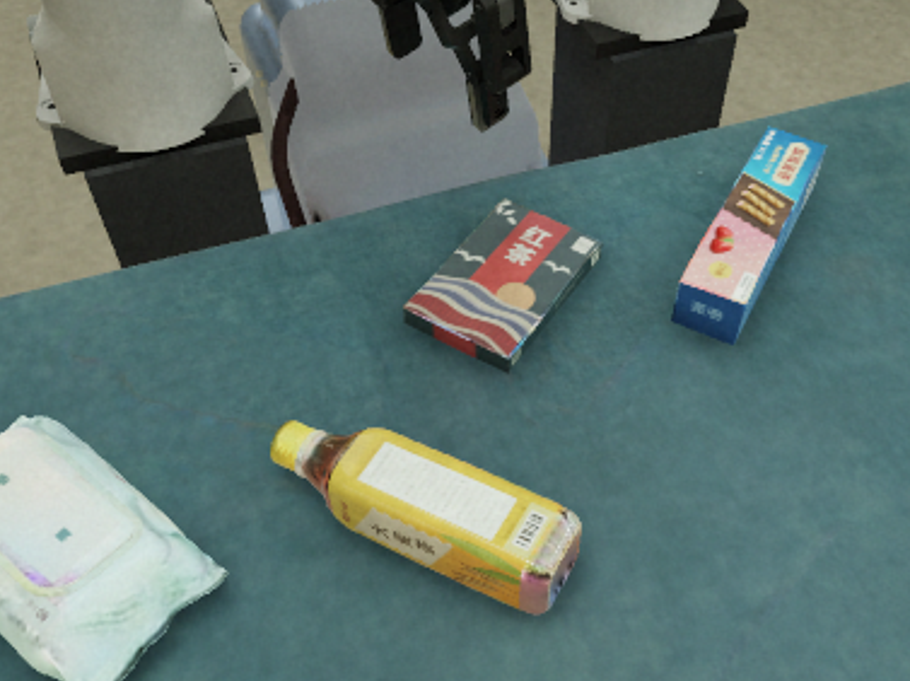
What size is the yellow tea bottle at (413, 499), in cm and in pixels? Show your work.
True span ~ 19.3 cm
Opposite edges: (299, 448), (569, 570)
Span in pixels = sqrt((569 - 299)**2 + (570 - 448)**2) = 296 px
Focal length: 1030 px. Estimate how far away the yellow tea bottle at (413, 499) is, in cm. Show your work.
Distance from the camera = focal length * true span / span in pixels = 1030 * 19.3 / 296 = 67.2 cm
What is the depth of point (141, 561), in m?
0.605
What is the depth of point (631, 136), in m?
1.101
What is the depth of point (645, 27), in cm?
101.1
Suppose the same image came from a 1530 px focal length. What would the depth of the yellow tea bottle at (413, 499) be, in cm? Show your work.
Distance from the camera = focal length * true span / span in pixels = 1530 * 19.3 / 296 = 99.8 cm
